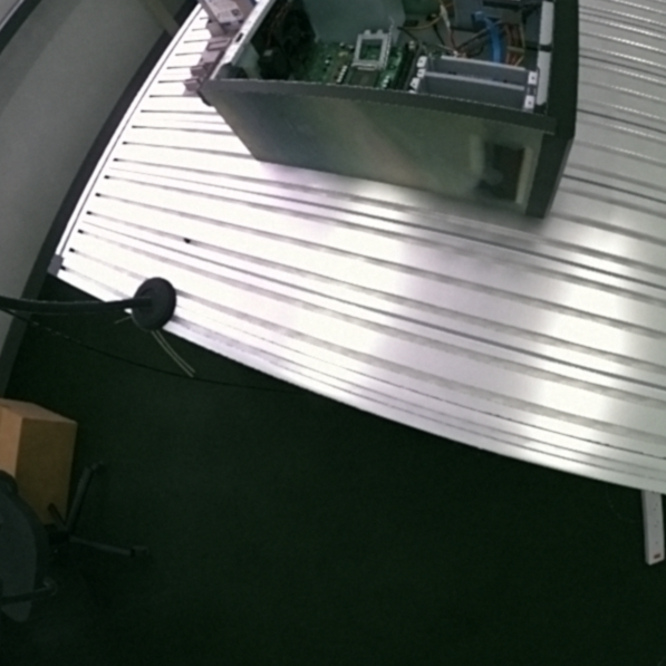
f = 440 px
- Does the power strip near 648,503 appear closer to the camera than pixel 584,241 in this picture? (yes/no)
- no
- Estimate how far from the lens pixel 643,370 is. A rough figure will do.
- ~43 cm
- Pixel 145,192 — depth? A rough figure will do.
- ~69 cm
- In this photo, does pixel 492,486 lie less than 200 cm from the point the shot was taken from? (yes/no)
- yes
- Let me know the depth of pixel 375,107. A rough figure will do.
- ~40 cm
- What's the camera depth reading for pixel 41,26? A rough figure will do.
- ~126 cm
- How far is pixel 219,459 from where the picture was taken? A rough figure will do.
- ~142 cm
